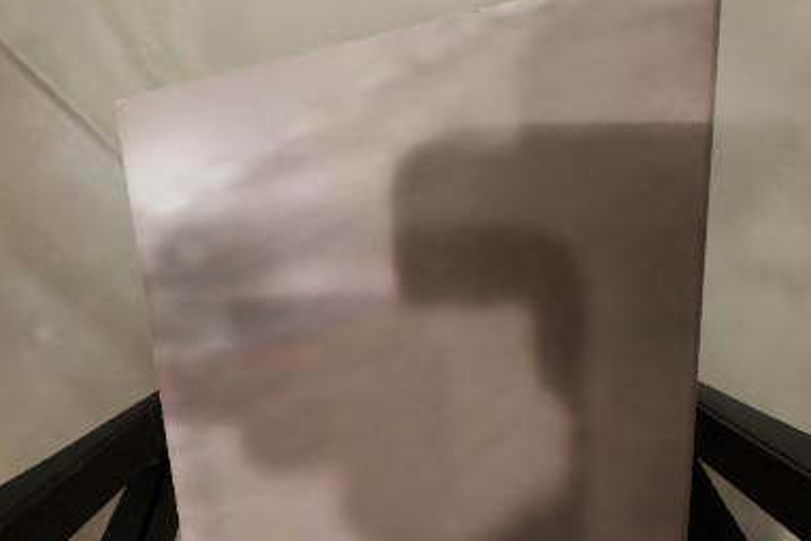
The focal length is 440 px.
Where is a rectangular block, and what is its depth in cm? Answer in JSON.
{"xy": [375, 420], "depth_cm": 4.6}
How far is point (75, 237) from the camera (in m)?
0.108
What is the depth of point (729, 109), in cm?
11.1
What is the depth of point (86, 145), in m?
0.106
